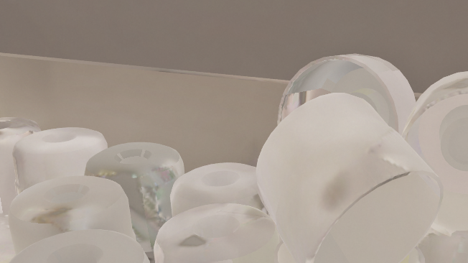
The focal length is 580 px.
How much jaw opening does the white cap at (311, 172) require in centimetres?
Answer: about 7.8 cm
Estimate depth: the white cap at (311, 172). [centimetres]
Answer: about 20.7 cm
